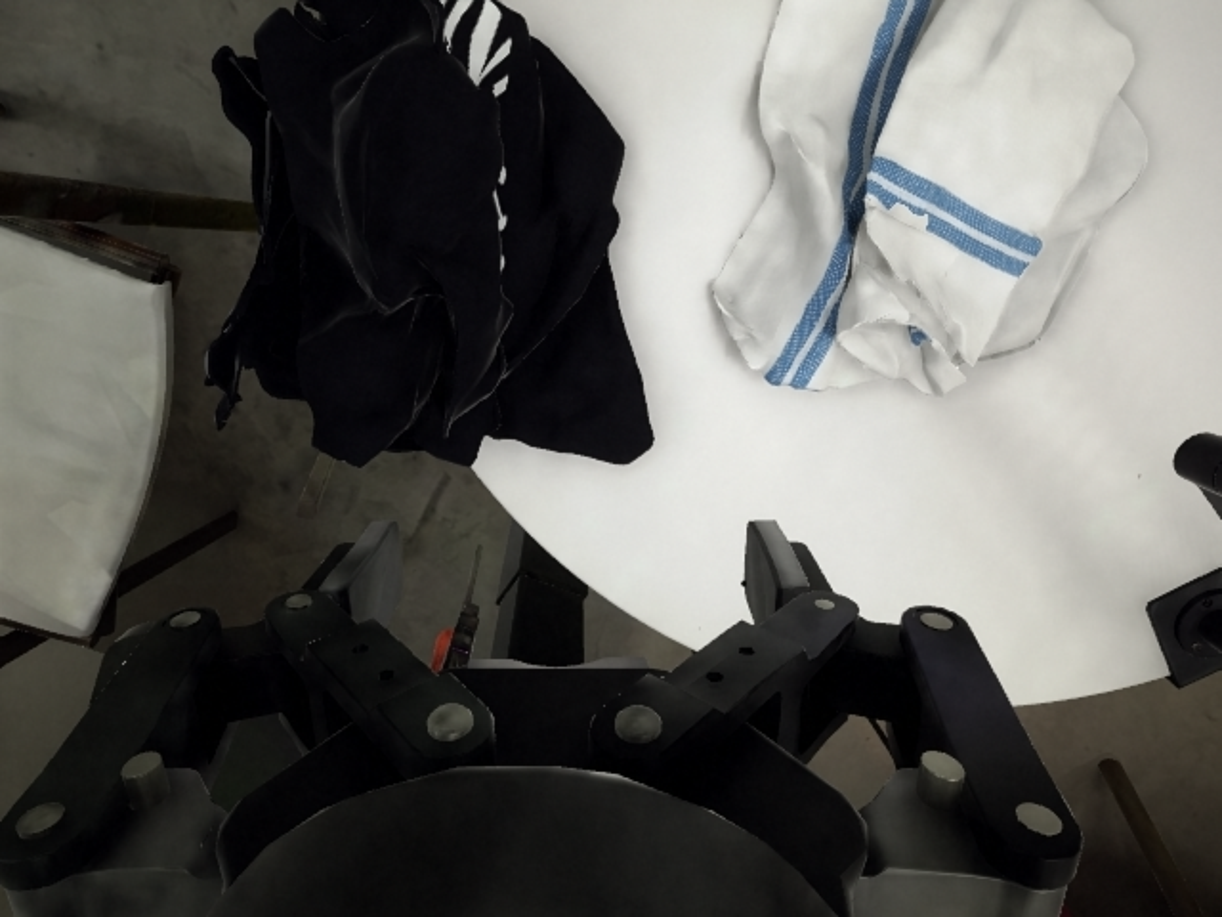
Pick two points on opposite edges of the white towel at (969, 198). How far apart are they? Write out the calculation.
Physical size ~ 22.0 cm
Opposite edges: (766, 198), (1122, 198)
Size in the image = 1122 - 766 = 356 px
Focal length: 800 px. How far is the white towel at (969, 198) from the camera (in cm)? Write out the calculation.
Distance = focal length * physical size / size in the image = 800 * 22.0 / 356 = 49.4 cm
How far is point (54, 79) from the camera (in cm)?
109.8
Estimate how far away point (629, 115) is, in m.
0.484
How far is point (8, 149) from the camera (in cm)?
112.5
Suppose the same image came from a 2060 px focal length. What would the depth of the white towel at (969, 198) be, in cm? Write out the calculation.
Distance = focal length * physical size / size in the image = 2060 * 22.0 / 356 = 127.3 cm
